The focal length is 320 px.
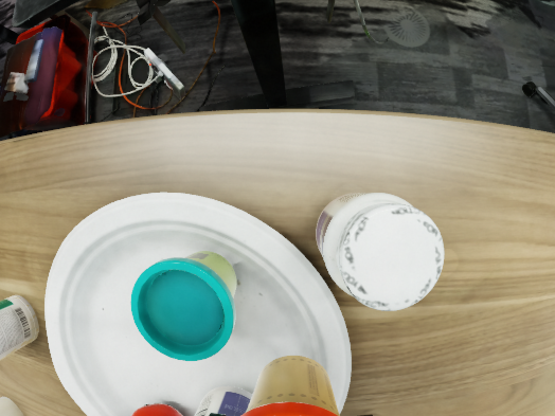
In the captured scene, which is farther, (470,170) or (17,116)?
(17,116)

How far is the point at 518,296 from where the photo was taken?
181 mm

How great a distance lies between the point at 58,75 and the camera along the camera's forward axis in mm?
959

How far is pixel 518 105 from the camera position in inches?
45.96

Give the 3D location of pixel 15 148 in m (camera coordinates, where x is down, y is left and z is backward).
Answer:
(-0.050, 0.218, -0.199)

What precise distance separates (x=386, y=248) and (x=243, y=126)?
119 mm

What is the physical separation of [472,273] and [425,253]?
11.5 centimetres

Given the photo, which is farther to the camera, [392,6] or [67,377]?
[392,6]

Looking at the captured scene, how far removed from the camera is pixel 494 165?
17.9 cm

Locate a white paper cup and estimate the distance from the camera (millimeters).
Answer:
(2, 413), 191 millimeters

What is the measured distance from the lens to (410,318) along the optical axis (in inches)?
7.36

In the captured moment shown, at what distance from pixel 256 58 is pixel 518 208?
2.289 ft

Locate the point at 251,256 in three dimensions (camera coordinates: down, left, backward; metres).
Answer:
(0.027, 0.015, -0.175)

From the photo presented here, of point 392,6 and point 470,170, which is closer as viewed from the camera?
point 470,170

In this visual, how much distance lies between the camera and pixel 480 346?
18.5 cm

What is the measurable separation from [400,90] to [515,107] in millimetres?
613

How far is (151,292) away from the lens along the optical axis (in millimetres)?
141

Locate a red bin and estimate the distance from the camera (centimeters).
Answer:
[46,91], 93.0 centimeters

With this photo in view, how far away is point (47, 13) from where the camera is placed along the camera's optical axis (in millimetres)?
262
